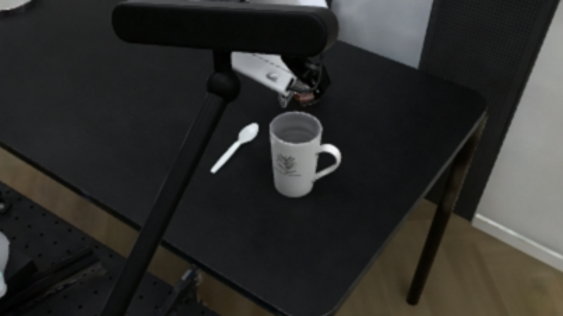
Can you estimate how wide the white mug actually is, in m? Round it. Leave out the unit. 0.11
